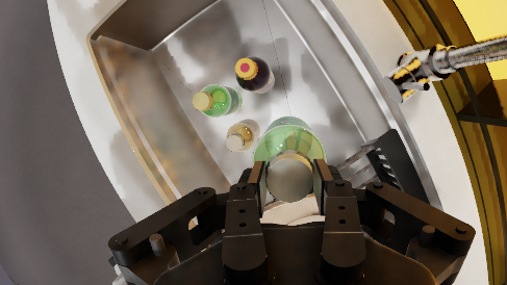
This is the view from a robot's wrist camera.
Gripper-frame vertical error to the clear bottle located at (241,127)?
Go 0.030 metres down.
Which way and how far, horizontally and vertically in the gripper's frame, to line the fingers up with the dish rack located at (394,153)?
Go 0.182 metres right and 0.060 metres down.
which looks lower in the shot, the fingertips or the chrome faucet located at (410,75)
In the shot, the fingertips appear lower than the chrome faucet located at (410,75).
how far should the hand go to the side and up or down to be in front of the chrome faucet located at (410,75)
Shift it 0.150 metres right and 0.070 metres up.
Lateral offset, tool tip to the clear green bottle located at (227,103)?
Should be 0.106 metres left.
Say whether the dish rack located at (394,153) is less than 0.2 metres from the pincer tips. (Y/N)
N
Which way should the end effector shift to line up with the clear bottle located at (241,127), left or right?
For the clear bottle located at (241,127), it's left.
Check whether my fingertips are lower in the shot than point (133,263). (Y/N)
N.
